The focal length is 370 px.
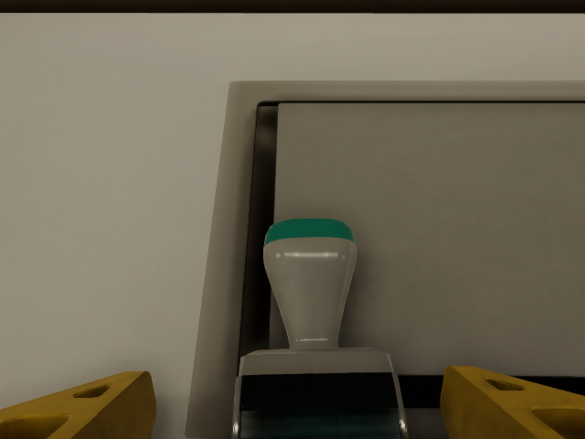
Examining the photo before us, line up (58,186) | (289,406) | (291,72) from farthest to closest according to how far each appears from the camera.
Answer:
(291,72) > (58,186) > (289,406)

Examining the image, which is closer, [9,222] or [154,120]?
[9,222]

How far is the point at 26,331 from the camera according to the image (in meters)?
0.115

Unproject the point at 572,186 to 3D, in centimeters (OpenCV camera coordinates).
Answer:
(10.3, -1.2, 13.6)

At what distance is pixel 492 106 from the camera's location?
0.155 m

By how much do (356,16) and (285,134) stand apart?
85 mm

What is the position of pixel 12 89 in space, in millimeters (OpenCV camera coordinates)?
(-124, -58, 165)

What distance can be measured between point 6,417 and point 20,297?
0.067m

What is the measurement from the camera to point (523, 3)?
0.212 meters

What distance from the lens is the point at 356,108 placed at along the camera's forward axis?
155 millimetres

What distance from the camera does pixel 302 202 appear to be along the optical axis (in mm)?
134

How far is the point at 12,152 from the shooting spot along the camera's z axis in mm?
148

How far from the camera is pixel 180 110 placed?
158 mm

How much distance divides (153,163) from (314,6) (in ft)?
0.465

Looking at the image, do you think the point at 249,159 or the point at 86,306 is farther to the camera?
the point at 249,159

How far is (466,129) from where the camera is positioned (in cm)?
14.9

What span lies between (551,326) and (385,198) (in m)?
0.064
